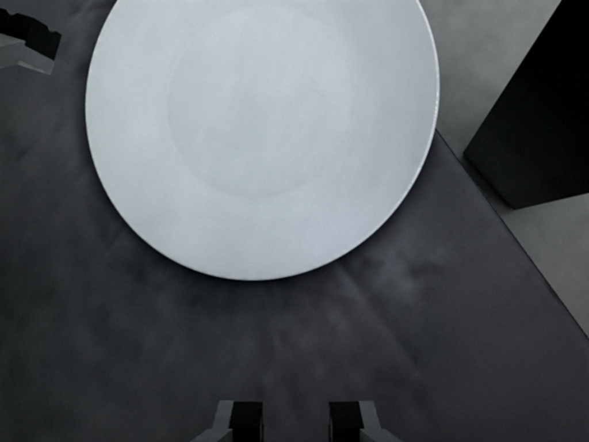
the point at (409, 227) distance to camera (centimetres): 24.7
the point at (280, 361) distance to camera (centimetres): 25.9
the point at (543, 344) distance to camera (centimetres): 23.3
